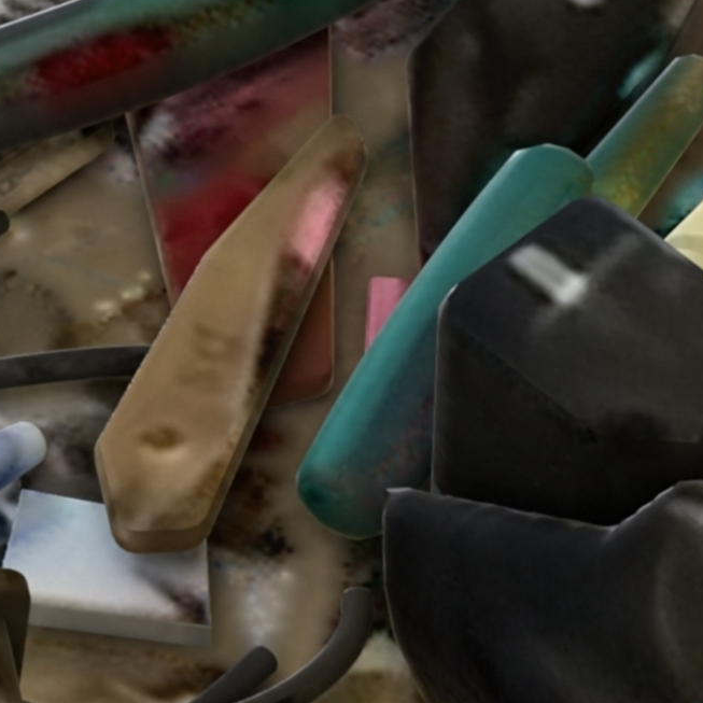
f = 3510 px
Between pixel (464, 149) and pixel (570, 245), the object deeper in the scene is pixel (464, 149).
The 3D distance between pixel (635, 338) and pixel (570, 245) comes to 21 mm.
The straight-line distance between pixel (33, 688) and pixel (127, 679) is 16 mm.
